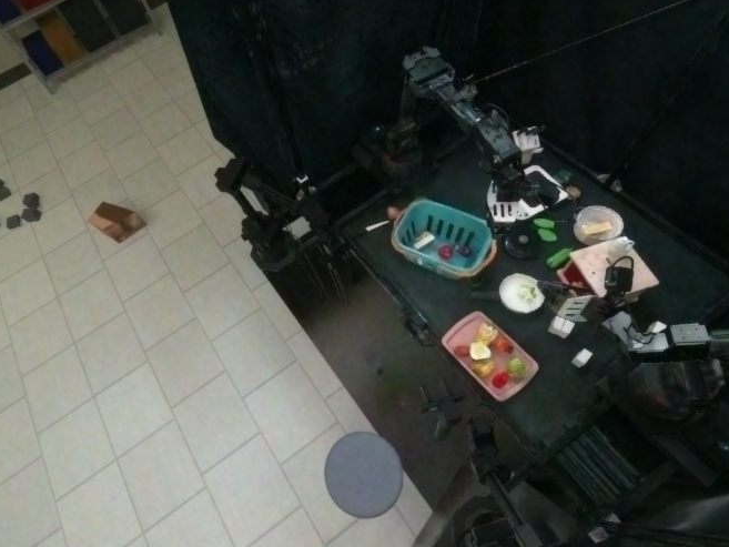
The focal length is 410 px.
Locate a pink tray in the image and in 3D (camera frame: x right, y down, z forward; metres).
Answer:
(464, 336), at (0.263, 0.176, 1.196)

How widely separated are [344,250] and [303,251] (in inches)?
9.02

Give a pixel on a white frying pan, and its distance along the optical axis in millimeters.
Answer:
(509,284), 1262 millimeters

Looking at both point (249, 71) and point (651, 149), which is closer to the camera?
point (249, 71)

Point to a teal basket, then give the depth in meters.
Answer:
(469, 223), 1.242 meters

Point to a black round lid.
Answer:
[533, 244]

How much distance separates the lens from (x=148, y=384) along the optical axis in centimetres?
192.0

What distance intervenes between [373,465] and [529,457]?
754mm

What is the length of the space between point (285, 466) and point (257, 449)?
14.5 centimetres

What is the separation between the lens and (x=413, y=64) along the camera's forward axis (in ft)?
3.329

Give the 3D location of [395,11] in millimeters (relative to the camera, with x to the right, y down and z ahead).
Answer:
(74, -743, 1185)

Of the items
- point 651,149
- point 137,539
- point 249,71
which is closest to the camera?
point 249,71

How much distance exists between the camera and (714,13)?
3.140 ft

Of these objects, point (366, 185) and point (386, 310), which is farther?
point (386, 310)

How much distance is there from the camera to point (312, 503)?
168.1cm

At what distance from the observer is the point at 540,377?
1.143m

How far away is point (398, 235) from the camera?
1233mm

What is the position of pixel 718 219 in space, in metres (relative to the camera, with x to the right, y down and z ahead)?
(0.907, -0.143, 1.212)

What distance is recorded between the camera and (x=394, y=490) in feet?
4.210

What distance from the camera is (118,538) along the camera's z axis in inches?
63.94

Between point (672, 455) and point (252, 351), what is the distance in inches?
61.98
